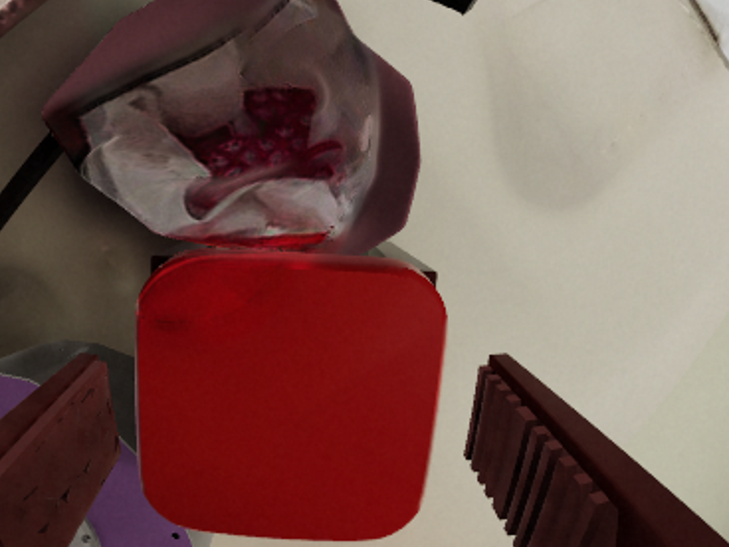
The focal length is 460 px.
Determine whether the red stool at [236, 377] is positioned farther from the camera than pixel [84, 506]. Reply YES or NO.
YES
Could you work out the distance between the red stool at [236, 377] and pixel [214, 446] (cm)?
roughly 7.4 centimetres
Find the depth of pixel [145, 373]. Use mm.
roughly 380 millimetres
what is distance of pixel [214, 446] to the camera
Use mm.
roughly 394 millimetres
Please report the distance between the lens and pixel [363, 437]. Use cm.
roughly 41.1 centimetres
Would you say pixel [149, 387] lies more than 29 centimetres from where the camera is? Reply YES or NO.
YES
